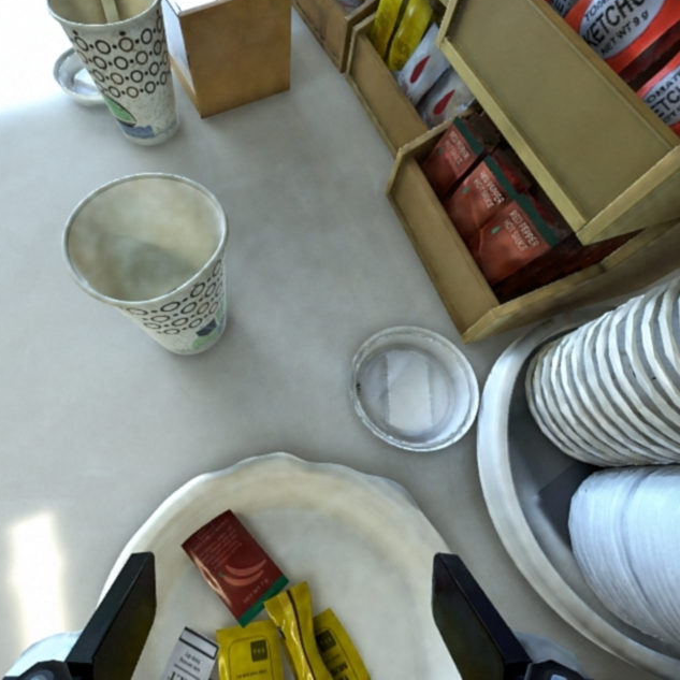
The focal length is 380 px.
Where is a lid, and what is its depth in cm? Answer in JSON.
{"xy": [402, 404], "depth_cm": 27.8}
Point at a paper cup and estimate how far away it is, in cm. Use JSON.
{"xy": [158, 225], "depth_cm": 25.3}
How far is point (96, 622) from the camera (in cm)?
8.9
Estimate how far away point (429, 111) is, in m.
0.334
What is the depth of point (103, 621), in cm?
8.9
